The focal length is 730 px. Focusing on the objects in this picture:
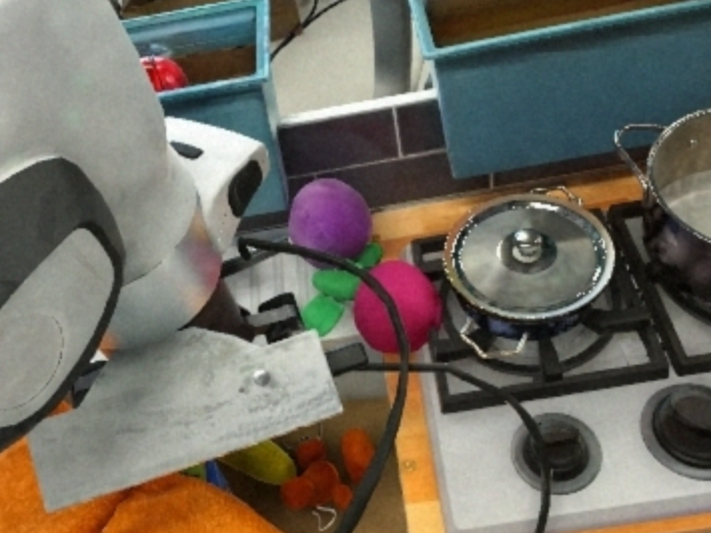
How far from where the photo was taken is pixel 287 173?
546 mm

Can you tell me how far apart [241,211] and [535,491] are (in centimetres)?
22.2

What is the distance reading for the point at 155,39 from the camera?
50.5cm

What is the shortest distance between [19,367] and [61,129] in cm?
7.7

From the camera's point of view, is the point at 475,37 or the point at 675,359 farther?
the point at 475,37

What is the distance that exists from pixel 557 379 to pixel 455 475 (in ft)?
0.273

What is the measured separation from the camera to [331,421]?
57.0 centimetres

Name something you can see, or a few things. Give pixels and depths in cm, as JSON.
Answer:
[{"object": "steel pot lid", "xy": [525, 239], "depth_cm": 43.0}, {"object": "purple toy", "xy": [349, 217], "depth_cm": 51.3}, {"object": "stove knob", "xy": [695, 411], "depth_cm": 39.7}, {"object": "orange toy food", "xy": [315, 489], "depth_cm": 50.6}]

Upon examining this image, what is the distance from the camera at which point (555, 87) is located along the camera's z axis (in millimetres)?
462

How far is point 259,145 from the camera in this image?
374 millimetres

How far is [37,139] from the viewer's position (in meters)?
0.231

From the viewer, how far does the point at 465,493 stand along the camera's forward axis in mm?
409

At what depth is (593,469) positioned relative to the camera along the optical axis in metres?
0.404

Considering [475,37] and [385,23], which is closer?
[475,37]

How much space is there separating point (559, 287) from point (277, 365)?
0.186m

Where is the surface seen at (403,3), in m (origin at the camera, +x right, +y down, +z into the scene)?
(0.053, -0.287, 0.803)

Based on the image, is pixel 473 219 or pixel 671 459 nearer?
pixel 671 459

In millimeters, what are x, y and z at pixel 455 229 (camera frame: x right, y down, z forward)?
(63, -23, 464)
